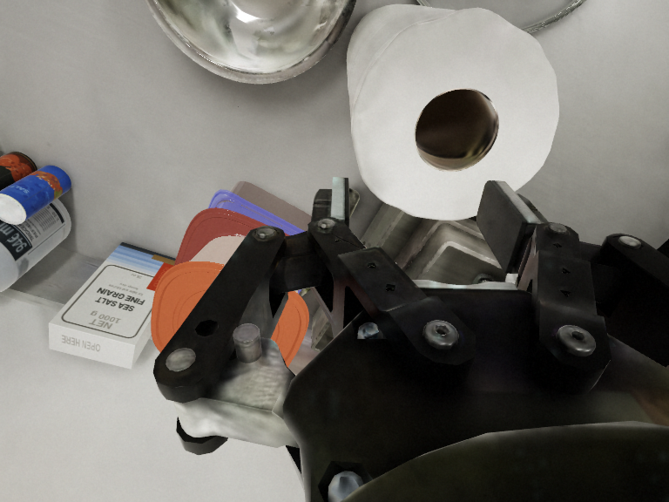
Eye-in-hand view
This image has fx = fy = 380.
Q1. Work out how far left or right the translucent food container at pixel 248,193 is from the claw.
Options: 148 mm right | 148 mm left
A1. 148 mm left

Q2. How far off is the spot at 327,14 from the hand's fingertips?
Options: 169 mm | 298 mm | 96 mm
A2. 298 mm

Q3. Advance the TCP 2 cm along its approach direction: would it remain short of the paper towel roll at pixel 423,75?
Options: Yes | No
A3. Yes

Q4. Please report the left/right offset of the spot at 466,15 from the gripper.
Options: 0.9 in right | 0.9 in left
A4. 0.9 in right

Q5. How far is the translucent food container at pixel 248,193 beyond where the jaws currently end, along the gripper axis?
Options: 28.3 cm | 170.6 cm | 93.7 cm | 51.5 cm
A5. 28.3 cm

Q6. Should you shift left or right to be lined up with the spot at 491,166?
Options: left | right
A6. right

